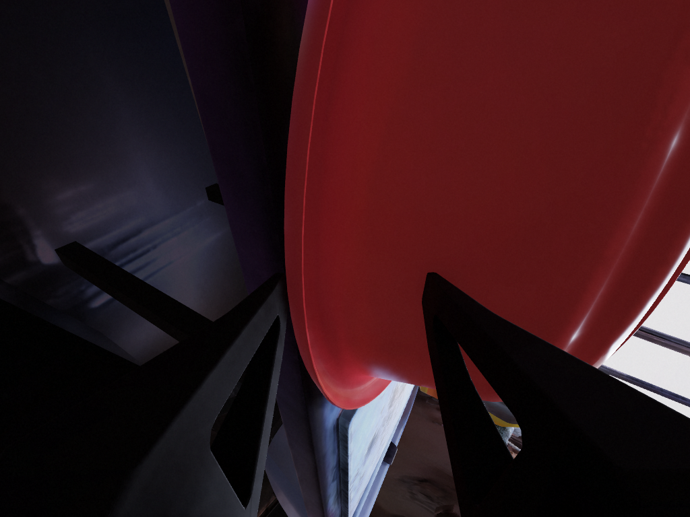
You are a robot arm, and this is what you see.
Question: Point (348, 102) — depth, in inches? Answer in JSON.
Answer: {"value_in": 4}

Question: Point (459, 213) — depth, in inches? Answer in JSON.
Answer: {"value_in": 4}

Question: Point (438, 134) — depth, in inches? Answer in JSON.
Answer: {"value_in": 4}

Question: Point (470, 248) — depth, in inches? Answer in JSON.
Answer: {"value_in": 4}

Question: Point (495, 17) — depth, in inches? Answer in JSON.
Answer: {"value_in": 3}

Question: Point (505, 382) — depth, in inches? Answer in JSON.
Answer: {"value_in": 2}

